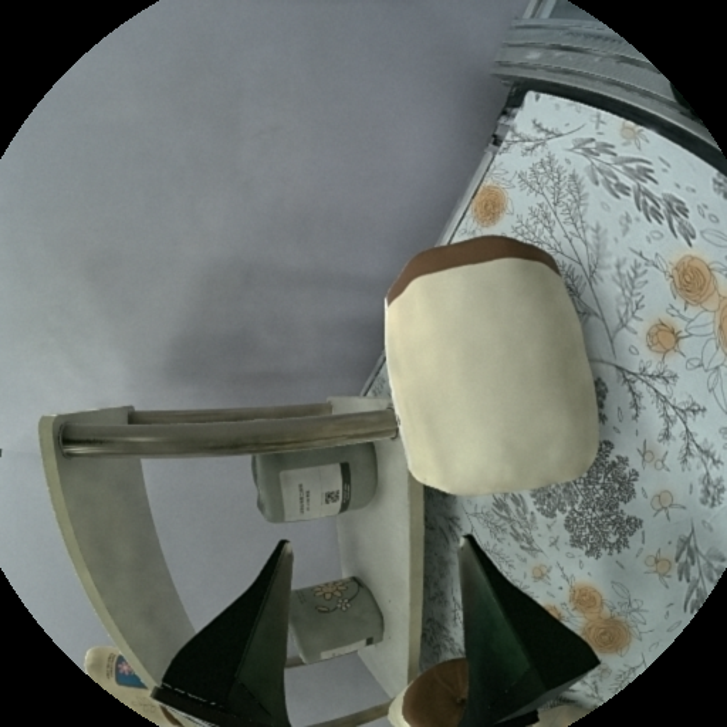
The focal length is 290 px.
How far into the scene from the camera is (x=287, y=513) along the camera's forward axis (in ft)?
0.746

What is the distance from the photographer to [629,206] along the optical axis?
0.101 m

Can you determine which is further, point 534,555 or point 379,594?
point 379,594

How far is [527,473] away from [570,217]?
170 mm

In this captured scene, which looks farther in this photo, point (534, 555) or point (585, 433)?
point (534, 555)

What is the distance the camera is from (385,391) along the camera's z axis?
15.04 inches

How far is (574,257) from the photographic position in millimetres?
146

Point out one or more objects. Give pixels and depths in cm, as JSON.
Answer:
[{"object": "beige paper towel roll", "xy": [463, 385], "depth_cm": 10.8}, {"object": "gray paper towel roll", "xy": [320, 636], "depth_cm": 21.8}]

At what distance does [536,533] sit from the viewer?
0.169 meters

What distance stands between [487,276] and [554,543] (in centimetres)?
19.8

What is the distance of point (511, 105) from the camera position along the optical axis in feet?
0.541

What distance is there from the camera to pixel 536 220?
0.169m

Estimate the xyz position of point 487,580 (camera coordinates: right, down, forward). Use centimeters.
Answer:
(4.4, 7.7, 7.5)

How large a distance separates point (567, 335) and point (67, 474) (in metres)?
0.318

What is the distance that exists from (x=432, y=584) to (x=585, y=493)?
243 mm

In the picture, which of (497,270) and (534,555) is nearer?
(497,270)

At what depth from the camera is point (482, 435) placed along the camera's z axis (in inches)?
3.97

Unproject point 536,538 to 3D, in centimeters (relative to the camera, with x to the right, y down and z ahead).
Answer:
(13.6, 13.8, 16.8)
